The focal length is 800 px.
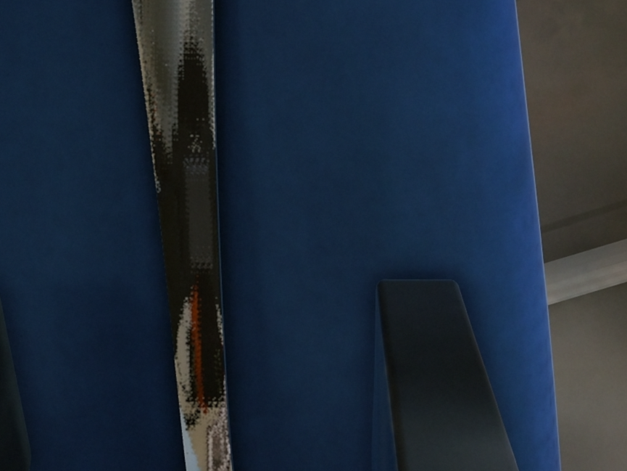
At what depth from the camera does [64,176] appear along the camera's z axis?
0.274ft

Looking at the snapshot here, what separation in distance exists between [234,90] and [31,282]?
32 mm

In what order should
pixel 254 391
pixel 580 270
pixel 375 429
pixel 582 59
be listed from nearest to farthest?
1. pixel 375 429
2. pixel 254 391
3. pixel 582 59
4. pixel 580 270

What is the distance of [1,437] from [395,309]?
0.123ft

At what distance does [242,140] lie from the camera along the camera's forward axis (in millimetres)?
81

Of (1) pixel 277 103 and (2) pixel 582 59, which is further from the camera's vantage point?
(2) pixel 582 59

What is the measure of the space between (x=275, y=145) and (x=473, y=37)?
0.073 feet

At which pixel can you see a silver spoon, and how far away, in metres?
(173, 72), 0.073 metres

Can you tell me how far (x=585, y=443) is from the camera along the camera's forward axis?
804 millimetres

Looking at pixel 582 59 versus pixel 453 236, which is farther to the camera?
pixel 582 59

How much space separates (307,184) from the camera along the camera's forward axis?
0.272 ft

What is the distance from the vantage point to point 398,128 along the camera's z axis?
0.080 m

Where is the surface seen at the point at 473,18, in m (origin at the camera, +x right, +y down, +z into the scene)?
(0.015, -0.021, 0.077)

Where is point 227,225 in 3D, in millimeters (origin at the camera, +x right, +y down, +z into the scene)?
(-9, -1, 85)

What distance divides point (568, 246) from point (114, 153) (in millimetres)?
1078

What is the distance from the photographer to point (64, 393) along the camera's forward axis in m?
0.094

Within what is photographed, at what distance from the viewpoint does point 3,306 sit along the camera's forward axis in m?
0.090

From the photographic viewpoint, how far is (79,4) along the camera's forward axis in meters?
0.076
